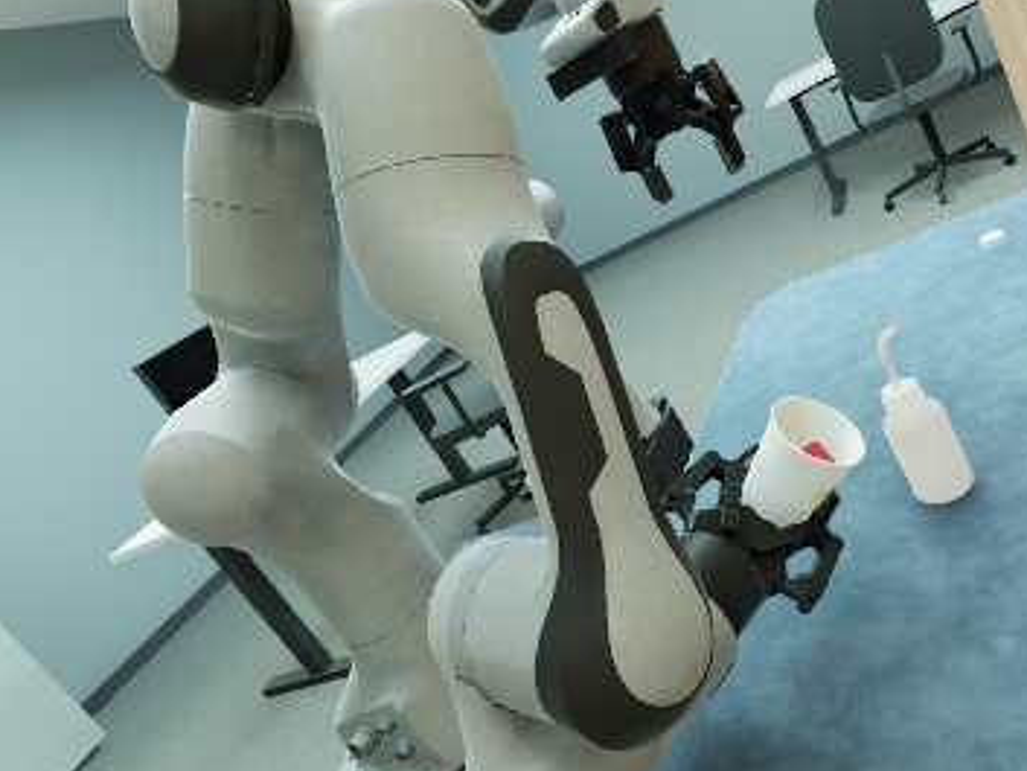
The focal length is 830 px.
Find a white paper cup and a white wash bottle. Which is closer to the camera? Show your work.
White paper cup: at (786, 490), depth ≈ 60.6 cm
White wash bottle: at (926, 449), depth ≈ 69.9 cm
Comparison: 60.6 < 69.9
Closer to the camera: white paper cup
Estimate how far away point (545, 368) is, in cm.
40.0
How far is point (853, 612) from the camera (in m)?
0.661
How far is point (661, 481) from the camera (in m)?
1.147
